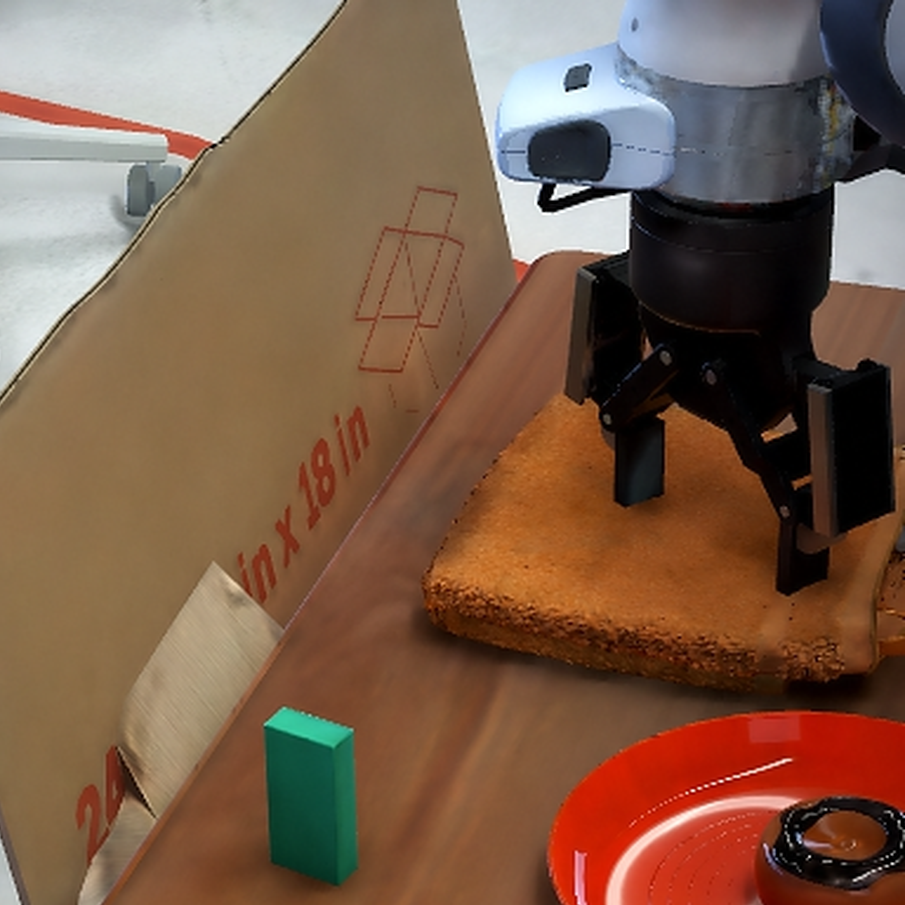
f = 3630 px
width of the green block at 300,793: 0.1 ft
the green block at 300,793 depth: 4.2 ft
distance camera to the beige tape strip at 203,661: 4.6 ft
